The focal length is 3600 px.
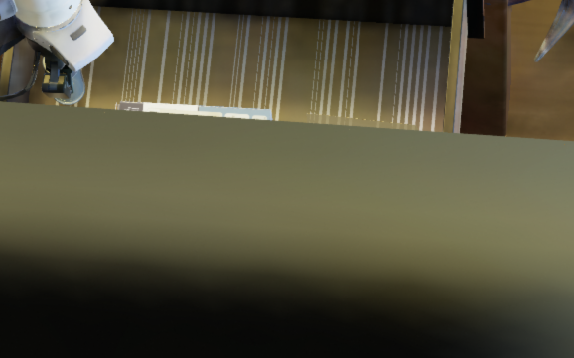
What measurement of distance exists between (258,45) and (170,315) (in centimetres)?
118.5

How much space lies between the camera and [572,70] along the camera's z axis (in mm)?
5549

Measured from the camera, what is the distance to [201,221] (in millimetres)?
3128

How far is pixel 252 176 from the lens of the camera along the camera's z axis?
301.4 centimetres

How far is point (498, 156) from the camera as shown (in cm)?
291.7

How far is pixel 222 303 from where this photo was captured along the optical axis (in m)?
3.323

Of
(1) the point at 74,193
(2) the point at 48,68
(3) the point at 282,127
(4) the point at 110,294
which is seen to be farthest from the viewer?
(2) the point at 48,68

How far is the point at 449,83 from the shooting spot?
4322 millimetres

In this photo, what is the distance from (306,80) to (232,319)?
1.162 meters

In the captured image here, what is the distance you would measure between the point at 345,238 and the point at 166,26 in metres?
1.437

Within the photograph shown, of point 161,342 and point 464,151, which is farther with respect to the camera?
point 161,342

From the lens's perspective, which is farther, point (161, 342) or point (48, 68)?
point (48, 68)

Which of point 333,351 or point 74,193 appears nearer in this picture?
point 74,193

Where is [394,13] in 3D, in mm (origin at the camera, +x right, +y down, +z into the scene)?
(134, -207, 4485)

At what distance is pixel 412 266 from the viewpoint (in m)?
3.178

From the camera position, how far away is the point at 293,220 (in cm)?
310.2

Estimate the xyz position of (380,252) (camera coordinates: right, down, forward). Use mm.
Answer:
(82, 64, 3153)

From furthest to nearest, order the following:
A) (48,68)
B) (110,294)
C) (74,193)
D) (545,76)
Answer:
(545,76), (48,68), (110,294), (74,193)

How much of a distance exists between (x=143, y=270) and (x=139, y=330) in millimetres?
171

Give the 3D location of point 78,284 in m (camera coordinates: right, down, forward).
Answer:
(-0.192, 0.097, 3.313)

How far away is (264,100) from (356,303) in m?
1.223

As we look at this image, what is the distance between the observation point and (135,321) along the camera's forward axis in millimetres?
3396

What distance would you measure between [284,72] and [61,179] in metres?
1.450
